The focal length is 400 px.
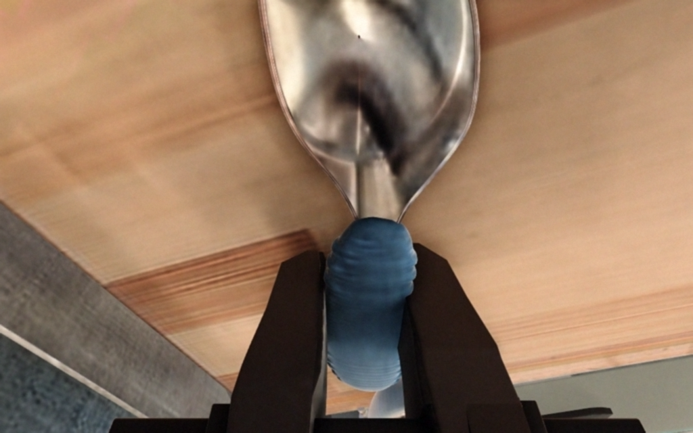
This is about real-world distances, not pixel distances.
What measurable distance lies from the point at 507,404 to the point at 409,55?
2.43 inches

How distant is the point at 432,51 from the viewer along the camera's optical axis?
6.3cm

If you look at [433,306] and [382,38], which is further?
[433,306]

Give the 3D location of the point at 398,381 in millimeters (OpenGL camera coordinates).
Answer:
(17, -54, -133)

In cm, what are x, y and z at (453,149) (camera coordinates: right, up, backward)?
(1.9, 1.2, -7.0)

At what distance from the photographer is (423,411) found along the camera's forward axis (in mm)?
73

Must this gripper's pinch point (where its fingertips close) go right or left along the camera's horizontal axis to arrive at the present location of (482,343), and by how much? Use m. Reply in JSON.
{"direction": "right", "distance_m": 0.021}

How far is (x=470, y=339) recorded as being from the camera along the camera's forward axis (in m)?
0.079

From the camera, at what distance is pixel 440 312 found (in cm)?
8.4

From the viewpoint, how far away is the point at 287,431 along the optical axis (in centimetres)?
6.6

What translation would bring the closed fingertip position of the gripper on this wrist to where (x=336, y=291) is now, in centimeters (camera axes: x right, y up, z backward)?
(-0.7, 0.1, 1.9)

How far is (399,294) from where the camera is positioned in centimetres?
8.7

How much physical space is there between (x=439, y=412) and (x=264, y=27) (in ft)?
0.226

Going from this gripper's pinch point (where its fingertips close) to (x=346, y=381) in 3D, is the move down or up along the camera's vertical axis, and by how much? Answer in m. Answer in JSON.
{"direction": "down", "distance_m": 0.033}

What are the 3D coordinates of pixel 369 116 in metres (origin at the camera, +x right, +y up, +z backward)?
(0.004, 0.017, -0.070)

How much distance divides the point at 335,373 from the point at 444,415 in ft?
0.199

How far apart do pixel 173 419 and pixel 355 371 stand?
0.052 metres

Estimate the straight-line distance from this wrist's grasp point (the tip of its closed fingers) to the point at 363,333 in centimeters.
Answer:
1.6

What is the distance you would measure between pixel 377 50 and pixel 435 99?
0.040 ft

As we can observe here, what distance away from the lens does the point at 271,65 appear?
6.4 cm

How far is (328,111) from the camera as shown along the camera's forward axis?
0.231 feet

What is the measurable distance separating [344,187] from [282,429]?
0.140 feet

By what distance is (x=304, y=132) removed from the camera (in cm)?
7.1
